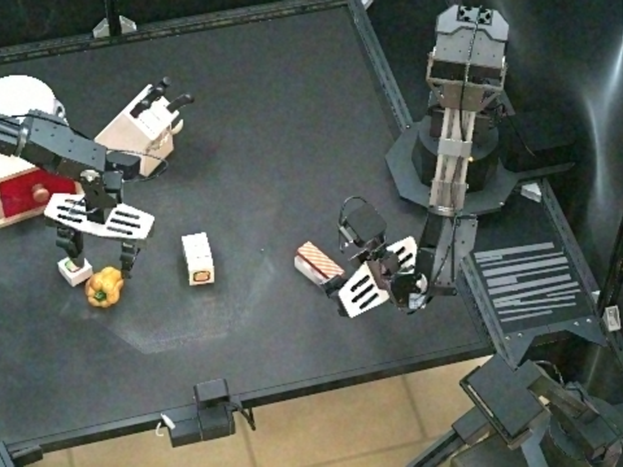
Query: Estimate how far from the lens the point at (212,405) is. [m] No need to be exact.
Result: 2.0
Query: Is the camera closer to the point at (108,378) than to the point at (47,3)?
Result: yes
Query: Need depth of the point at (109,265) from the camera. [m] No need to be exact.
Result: 2.2
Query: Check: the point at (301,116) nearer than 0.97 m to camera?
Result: no
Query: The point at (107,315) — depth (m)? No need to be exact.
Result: 2.1
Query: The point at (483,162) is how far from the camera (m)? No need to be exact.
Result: 2.2
